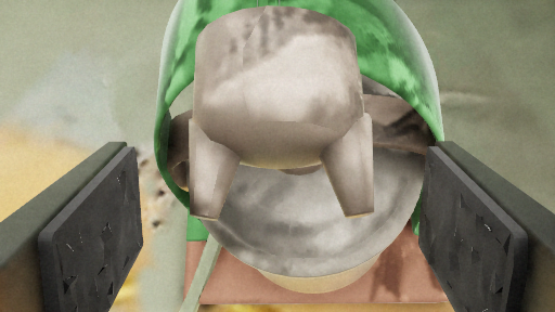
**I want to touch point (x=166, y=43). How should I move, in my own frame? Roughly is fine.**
The fingertips will meet point (x=166, y=43) after a gripper-frame move of 3 cm left, 3 cm up and 4 cm forward.

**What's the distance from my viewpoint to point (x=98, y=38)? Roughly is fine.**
From where the picture was taken, point (x=98, y=38) is about 40 cm away.

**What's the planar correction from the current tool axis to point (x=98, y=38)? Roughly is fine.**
The planar move that aligns the end effector with point (x=98, y=38) is 14 cm left and 1 cm up.

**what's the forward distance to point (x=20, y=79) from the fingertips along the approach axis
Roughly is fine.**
Depth-wise, along the approach, point (x=20, y=79) lies in front of the fingers by 29 cm.

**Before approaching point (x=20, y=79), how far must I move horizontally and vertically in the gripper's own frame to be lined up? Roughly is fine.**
The in-plane displacement from the gripper axis to point (x=20, y=79) amounts to 20 cm left and 2 cm down.

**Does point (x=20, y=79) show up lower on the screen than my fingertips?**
No.

